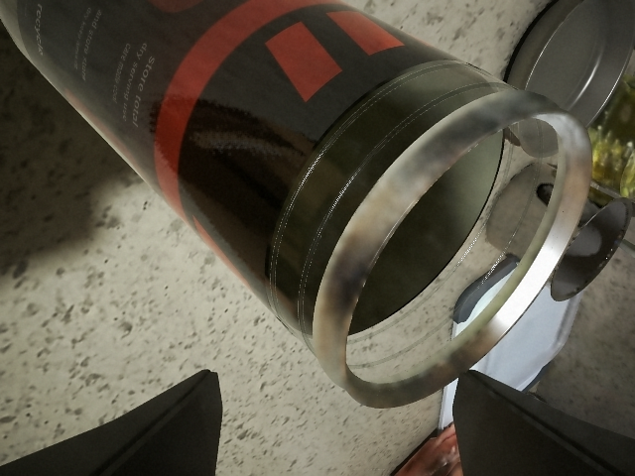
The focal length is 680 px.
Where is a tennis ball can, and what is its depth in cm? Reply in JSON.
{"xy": [455, 180], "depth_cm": 18.8}
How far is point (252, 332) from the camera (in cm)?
47.2
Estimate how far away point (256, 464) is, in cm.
57.5
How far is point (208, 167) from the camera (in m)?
0.148
